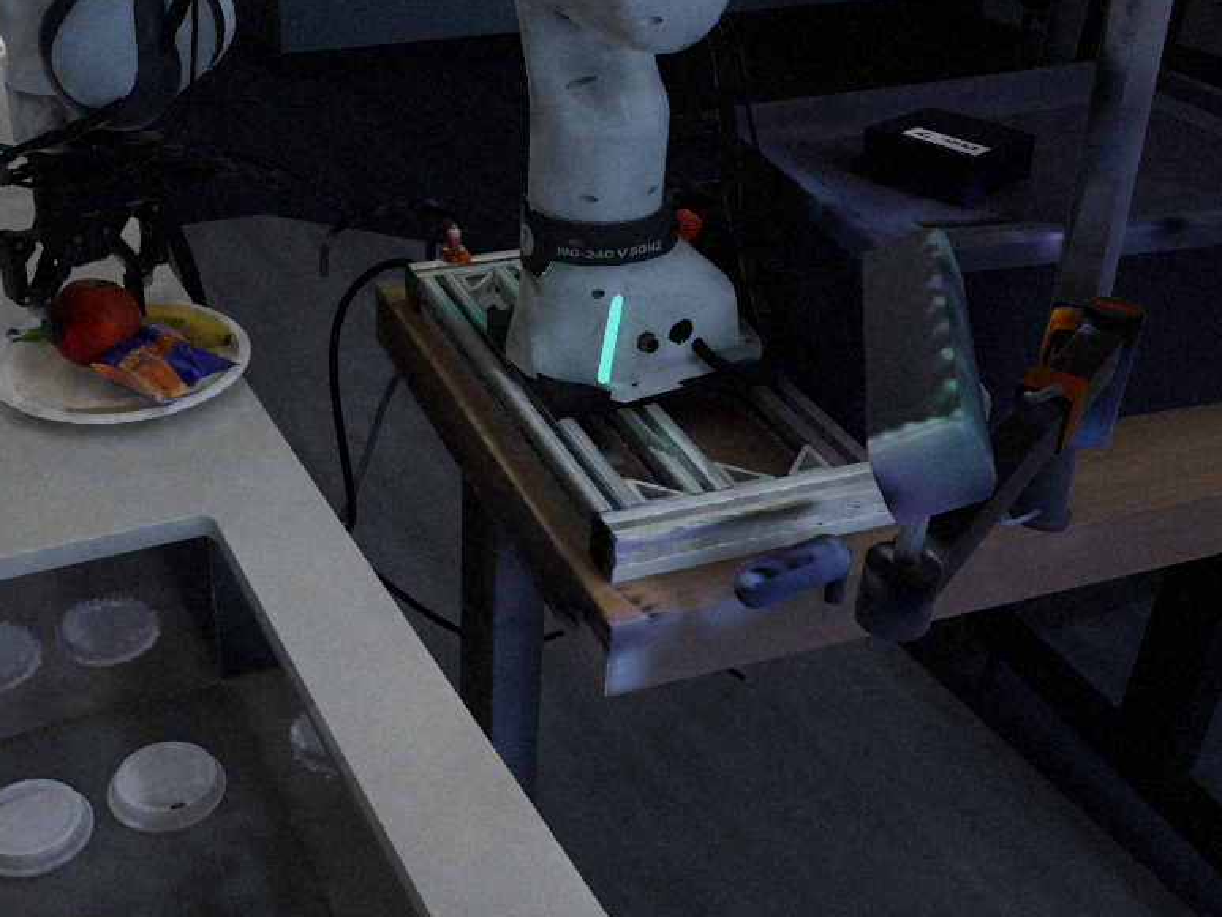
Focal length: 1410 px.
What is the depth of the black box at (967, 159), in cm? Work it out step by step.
Actual size: about 14.8 cm
Endpoints: (864, 132), (1029, 176)
Apparent size = sqrt((1029 - 864)^2 + (176 - 132)^2) = 171 px
Distance = focal length * actual size / apparent size = 1410 * 14.8 / 171 = 122.0 cm
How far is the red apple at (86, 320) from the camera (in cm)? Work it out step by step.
Actual size: about 7.0 cm
Endpoints: (61, 340), (126, 289)
Apparent size = sqrt((126 - 61)^2 + (340 - 289)^2) = 83 px
Distance = focal length * actual size / apparent size = 1410 * 7.0 / 83 = 118.9 cm
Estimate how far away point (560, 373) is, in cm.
116.0
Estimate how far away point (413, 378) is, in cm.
137.1
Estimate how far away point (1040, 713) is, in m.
2.21
